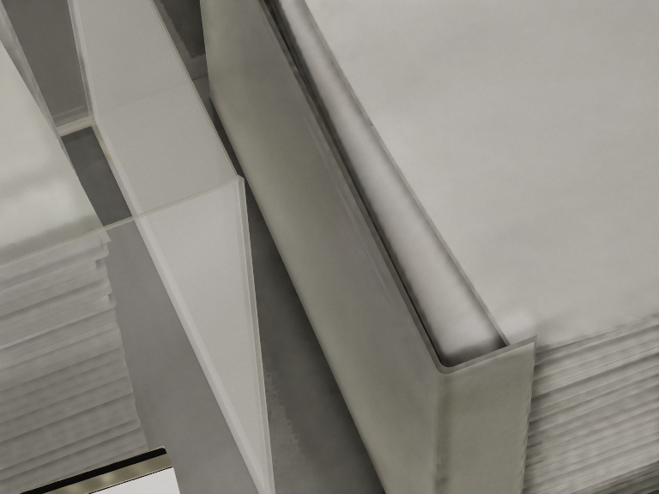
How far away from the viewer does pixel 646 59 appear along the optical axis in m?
0.571

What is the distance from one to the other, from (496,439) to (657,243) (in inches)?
2.22

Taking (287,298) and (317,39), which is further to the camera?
(287,298)

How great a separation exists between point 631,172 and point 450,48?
0.051 m

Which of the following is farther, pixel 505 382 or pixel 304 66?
pixel 304 66

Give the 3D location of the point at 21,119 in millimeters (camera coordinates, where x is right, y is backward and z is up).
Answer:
(-65, -523, 27)

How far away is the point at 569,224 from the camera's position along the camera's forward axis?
0.548 meters

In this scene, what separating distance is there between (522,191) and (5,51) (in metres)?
0.119

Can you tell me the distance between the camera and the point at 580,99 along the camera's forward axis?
22.27 inches

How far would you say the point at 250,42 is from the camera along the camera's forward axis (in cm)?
59.5

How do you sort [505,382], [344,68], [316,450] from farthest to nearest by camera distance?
[316,450], [344,68], [505,382]

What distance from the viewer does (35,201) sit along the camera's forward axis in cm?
51.6

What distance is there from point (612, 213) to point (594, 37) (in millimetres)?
47

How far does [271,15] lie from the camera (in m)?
0.586

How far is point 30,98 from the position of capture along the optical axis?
1.724 ft

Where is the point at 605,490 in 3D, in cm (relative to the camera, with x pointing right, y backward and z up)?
(6.8, -60.5, -6.0)

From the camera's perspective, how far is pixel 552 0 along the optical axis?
0.575 meters
